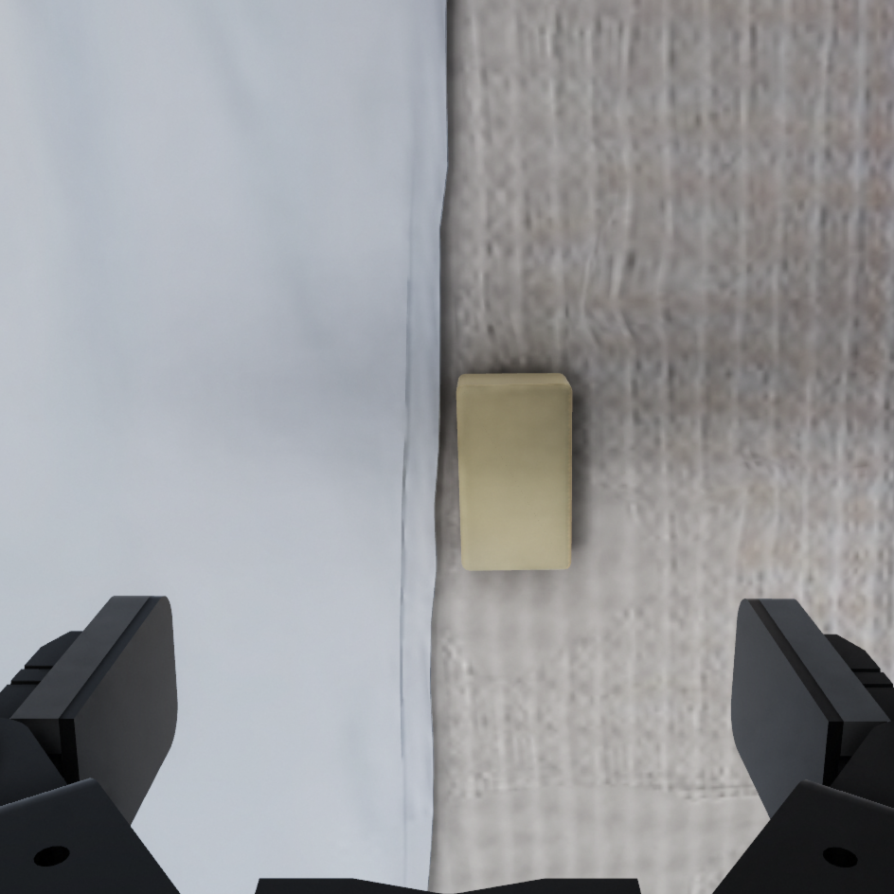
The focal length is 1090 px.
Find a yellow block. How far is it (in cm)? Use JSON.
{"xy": [506, 484], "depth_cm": 23.5}
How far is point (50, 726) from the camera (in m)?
0.11
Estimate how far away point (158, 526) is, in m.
0.25
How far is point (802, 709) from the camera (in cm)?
12.2
